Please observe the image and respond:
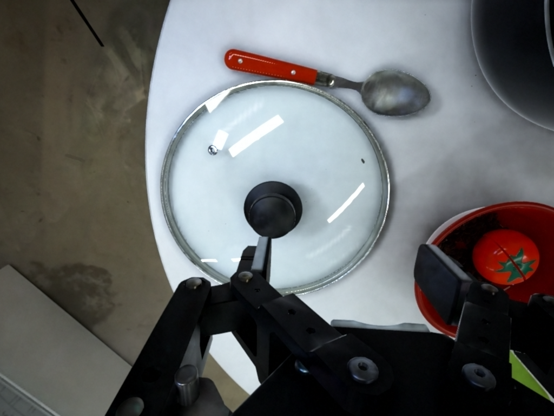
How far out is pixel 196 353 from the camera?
9.6 cm

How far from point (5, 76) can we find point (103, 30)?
376 mm

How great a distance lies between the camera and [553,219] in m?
0.288

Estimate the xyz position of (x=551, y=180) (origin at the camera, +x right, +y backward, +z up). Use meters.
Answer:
(0.291, -0.323, 0.030)

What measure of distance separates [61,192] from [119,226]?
0.778 feet

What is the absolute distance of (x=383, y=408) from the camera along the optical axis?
6.5 centimetres

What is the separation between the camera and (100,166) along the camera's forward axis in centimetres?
109.5

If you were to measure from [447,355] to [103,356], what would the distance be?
1.630 metres

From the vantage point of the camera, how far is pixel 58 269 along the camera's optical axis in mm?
1260

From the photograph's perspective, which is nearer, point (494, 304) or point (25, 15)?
point (494, 304)

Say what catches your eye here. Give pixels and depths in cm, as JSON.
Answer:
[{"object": "spoon", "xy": [408, 96], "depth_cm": 28.7}, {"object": "glass lid", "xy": [248, 153], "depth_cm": 29.6}, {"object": "red toy tomato", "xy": [489, 261], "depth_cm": 31.1}]

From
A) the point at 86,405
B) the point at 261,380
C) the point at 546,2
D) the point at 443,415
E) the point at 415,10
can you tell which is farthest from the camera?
the point at 86,405

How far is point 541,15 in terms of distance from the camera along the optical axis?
0.602ft

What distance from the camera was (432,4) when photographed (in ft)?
0.887

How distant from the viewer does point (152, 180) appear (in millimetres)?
339

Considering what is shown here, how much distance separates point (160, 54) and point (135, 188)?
92.7cm

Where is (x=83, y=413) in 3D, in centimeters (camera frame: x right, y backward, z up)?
(-73.9, -116.4, -78.4)
